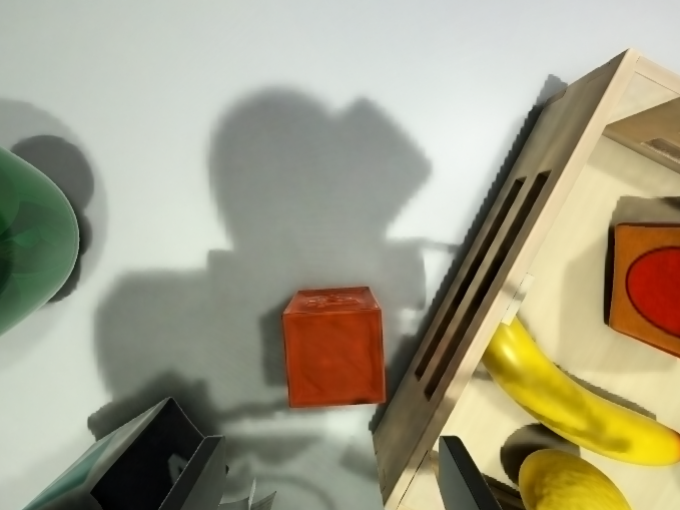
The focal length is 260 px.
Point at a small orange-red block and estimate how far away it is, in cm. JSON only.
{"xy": [319, 347], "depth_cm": 14.6}
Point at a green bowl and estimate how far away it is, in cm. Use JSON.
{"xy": [11, 284], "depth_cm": 13.1}
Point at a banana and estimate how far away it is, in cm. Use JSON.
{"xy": [508, 353], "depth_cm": 16.1}
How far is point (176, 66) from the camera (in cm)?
18.9
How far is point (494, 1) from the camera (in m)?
0.185
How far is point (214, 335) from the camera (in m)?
0.200
